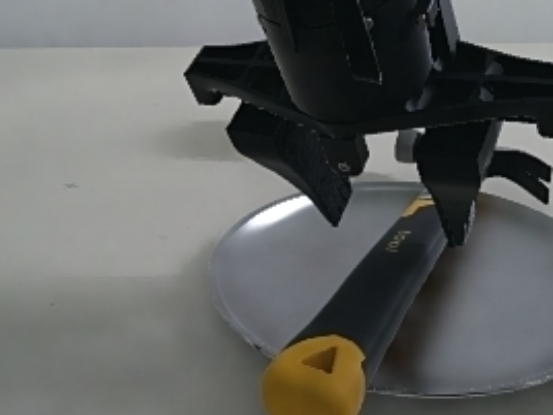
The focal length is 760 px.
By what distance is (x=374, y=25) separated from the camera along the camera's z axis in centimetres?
25.0

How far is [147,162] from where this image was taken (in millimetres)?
555

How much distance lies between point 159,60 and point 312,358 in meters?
0.585

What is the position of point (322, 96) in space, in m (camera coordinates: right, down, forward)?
(0.017, -0.041, 0.273)

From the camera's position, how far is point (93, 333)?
0.367m

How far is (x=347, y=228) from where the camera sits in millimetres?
452

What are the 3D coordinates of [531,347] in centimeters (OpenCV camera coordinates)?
(11.3, 6.2, 34.5)

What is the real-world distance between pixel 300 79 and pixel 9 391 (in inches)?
7.20

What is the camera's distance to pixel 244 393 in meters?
0.327

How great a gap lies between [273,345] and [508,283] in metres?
0.132

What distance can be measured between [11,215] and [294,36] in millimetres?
296

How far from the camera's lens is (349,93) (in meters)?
0.269

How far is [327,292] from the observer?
392mm

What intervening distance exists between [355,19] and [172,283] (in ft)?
0.783

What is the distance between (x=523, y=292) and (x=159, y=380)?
0.184 meters

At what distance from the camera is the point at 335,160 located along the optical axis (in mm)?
298

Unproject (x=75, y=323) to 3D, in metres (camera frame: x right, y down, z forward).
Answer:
(-0.097, 0.055, 0.375)

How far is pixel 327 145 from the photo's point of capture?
292 mm

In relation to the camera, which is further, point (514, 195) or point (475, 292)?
point (514, 195)
